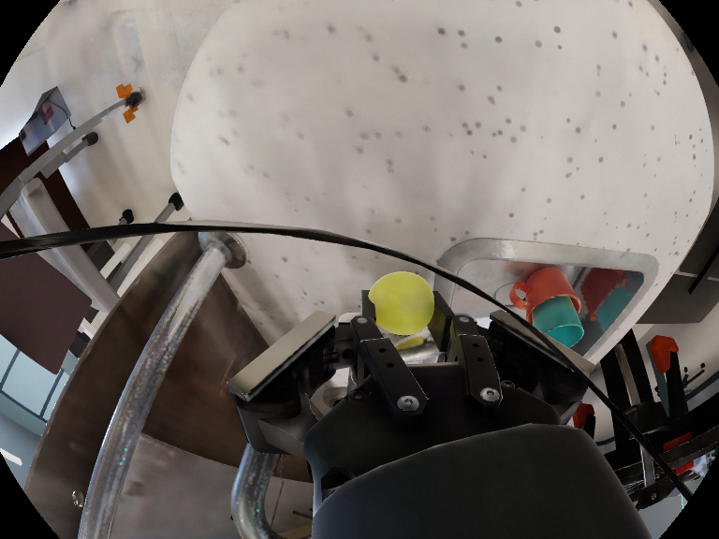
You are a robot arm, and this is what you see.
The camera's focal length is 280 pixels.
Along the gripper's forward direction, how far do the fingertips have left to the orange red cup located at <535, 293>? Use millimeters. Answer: approx. 45 millimeters
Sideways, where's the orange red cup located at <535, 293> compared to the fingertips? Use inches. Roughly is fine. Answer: right 5 inches
